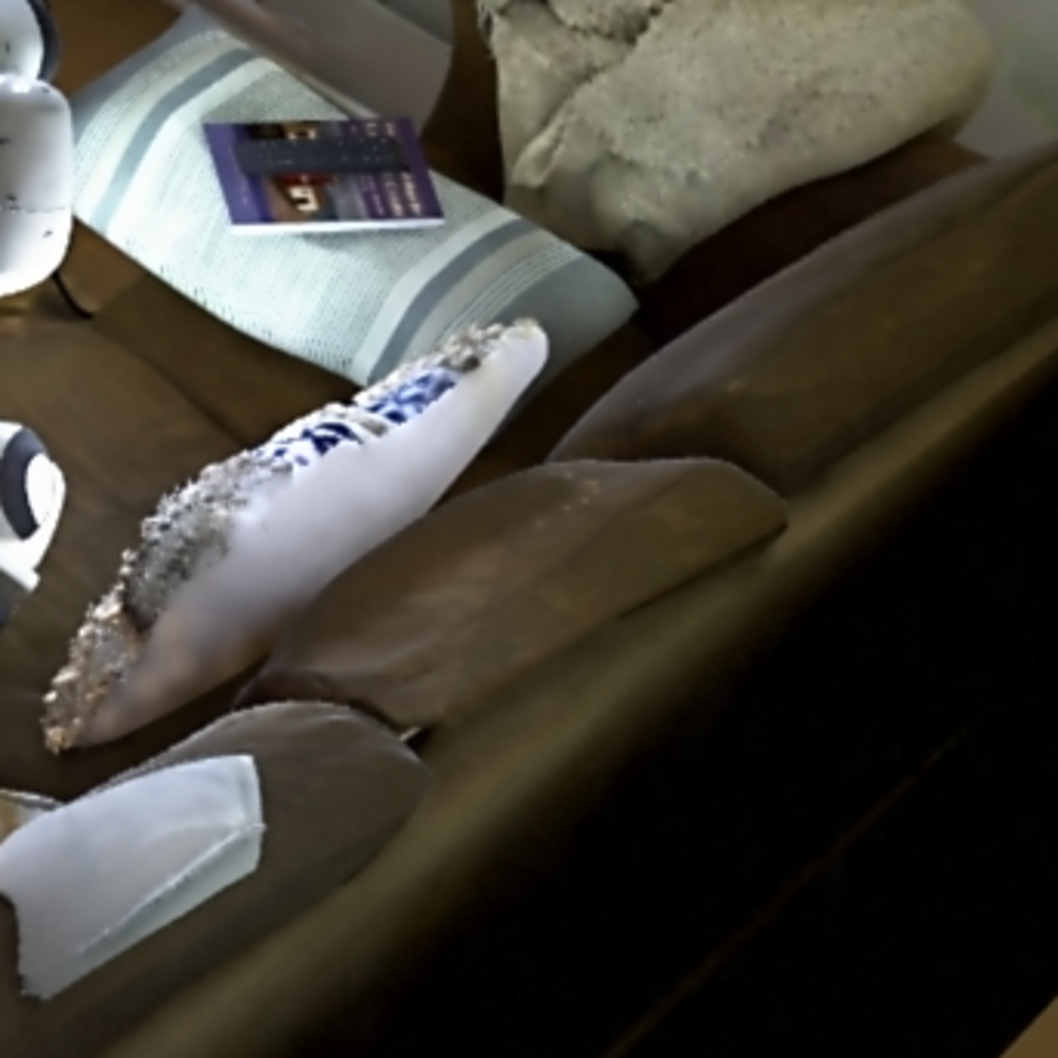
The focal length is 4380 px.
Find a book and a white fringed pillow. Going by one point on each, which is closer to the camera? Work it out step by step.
Book: at (322, 202), depth ≈ 458.4 cm
White fringed pillow: at (251, 575), depth ≈ 393.3 cm
Comparison: 393.3 < 458.4
Answer: white fringed pillow
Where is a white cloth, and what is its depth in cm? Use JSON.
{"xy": [134, 868], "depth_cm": 349.1}
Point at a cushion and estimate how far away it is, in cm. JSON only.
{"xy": [396, 636], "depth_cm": 387.9}
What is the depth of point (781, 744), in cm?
438.7
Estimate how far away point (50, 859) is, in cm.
348.2
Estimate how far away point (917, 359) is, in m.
4.259
